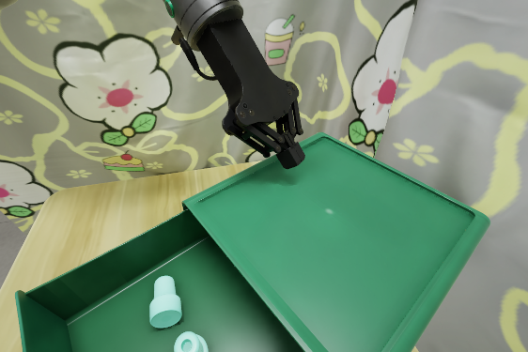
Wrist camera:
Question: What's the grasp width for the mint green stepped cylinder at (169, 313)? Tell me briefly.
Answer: 1.0 inches wide.

